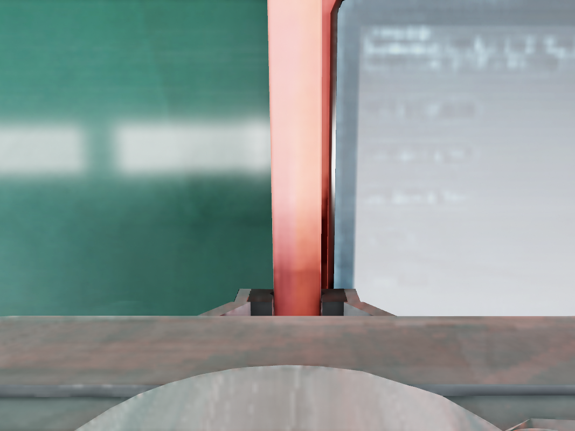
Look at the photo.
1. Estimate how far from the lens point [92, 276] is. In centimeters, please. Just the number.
28.3
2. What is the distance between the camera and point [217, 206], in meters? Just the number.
0.271
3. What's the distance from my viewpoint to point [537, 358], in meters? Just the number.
0.101
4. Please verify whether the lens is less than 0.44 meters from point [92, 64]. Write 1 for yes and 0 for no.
1
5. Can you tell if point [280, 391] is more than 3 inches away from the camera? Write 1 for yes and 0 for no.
0
